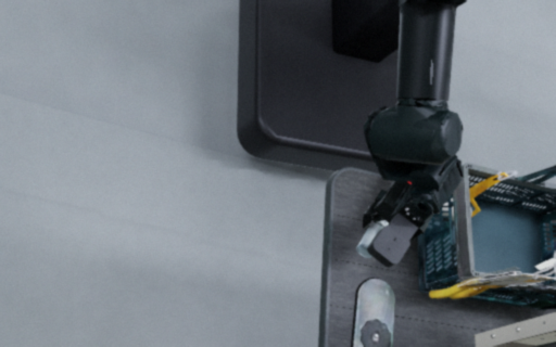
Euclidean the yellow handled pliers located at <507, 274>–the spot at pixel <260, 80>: 3.4 ft.
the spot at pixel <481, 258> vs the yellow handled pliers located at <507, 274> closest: The yellow handled pliers located at <507, 274>.
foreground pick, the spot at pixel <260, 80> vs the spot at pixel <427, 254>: The spot at pixel <427, 254>.
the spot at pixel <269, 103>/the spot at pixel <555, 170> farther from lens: The spot at pixel <269, 103>.
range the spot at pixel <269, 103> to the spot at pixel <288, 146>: 0.4 ft.
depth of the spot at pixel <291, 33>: 7.1 ft.
